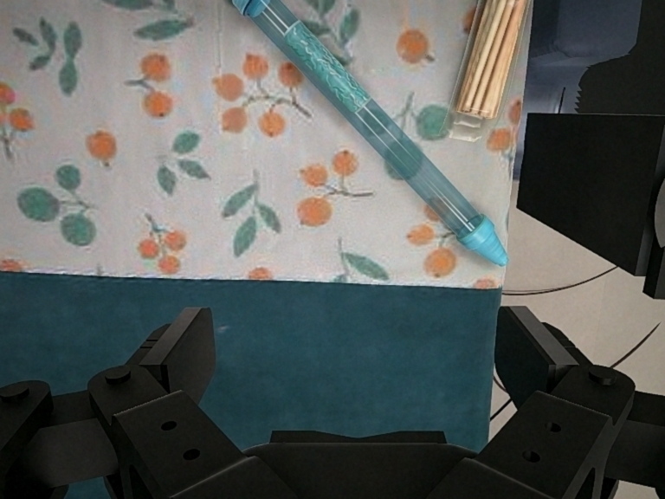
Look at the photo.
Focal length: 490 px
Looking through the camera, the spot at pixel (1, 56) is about 400 mm away.
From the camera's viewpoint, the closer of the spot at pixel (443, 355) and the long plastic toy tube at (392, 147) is the long plastic toy tube at (392, 147).
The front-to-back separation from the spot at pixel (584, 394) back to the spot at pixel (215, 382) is 386 mm.
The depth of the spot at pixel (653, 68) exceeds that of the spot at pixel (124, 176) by 481 mm.
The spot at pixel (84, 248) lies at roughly 444 mm from the camera.
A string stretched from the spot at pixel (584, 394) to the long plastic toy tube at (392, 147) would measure 310 mm.
